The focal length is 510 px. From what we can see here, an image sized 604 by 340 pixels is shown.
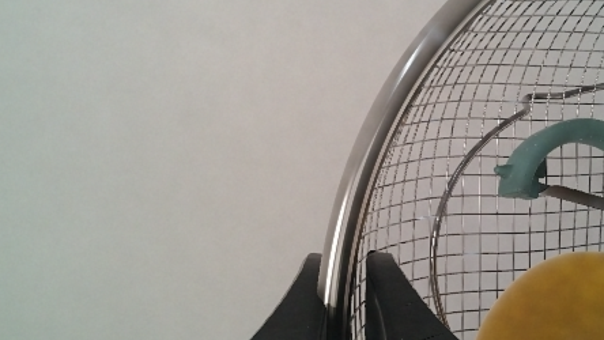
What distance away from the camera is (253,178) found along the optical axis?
22.7 cm

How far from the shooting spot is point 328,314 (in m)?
0.095

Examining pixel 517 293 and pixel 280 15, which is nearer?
pixel 517 293

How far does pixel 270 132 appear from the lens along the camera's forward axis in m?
0.227

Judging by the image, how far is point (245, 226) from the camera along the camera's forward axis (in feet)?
0.748

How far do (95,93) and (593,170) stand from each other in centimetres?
24.4

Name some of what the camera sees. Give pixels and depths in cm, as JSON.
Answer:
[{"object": "silver wire mesh basket", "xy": [471, 0], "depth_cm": 9.6}]

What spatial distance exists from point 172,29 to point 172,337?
0.129 meters

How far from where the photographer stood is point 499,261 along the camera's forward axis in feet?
0.830

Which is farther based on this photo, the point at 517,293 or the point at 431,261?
the point at 431,261

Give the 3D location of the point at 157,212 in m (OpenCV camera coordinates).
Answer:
(-0.059, 0.017, 0.221)

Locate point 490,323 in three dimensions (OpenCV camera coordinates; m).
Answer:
(0.053, 0.043, 0.140)

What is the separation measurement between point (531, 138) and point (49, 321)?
19.4 centimetres

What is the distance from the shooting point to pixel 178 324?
0.226 m

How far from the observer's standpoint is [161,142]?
21.9cm

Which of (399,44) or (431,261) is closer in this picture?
(431,261)

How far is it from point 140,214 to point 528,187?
0.152 m

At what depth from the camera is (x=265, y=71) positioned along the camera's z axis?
224mm
